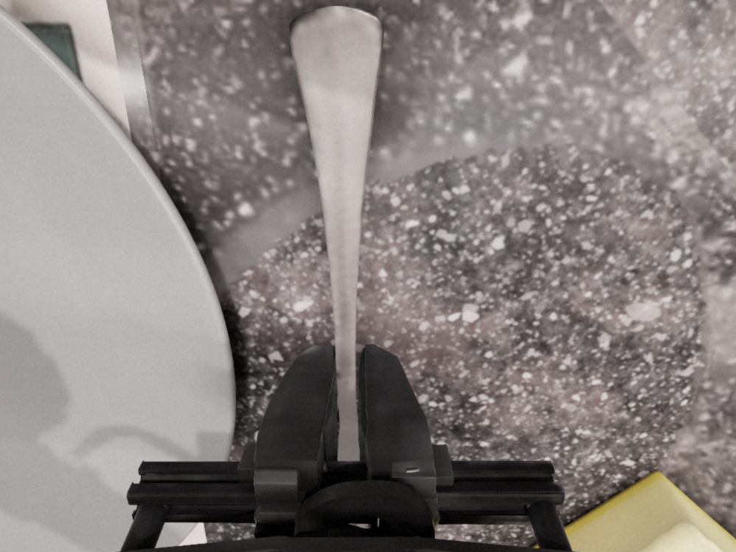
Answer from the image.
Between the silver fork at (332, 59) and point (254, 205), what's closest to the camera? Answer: The silver fork at (332, 59) sits closer.
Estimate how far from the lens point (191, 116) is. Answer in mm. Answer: Depth: 139 mm.
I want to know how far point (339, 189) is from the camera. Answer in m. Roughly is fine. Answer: 0.12 m from the camera.
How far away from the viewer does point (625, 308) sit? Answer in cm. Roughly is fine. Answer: Estimated at 16 cm.
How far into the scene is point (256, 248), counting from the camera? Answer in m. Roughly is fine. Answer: Roughly 0.16 m.
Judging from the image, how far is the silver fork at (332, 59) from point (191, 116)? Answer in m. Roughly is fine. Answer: The distance is about 0.05 m.
